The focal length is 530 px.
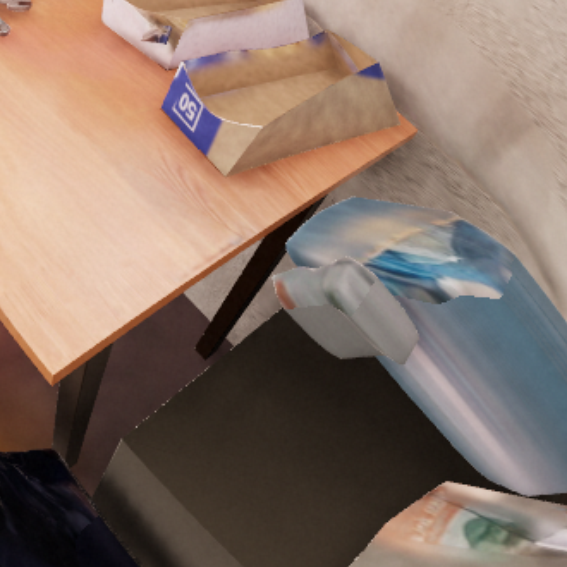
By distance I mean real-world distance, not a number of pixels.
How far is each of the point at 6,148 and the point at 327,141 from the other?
1.135 feet

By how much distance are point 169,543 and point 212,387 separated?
0.731ft

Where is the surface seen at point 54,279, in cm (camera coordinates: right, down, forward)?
(-16.5, -0.4, 35.4)

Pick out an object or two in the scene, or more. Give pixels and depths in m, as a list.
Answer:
- blue cardboard box (234, 112): 0.552 m
- blue sack (485, 349): 0.493 m

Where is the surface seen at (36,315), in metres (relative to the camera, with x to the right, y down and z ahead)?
(-0.169, 0.021, 0.333)

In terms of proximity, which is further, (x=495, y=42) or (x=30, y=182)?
(x=495, y=42)

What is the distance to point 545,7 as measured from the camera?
546 mm

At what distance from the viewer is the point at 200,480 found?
517 mm

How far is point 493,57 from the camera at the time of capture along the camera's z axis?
24.46 inches

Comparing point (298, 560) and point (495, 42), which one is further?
point (495, 42)

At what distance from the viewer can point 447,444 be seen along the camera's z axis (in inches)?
26.99

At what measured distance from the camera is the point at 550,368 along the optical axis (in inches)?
20.91

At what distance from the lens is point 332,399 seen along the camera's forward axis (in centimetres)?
64.6

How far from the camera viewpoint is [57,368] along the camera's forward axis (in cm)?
31.9

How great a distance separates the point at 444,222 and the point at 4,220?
0.450 m

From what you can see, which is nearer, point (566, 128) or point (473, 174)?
point (566, 128)

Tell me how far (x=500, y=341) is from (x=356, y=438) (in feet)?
0.736

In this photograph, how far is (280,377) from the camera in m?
0.633
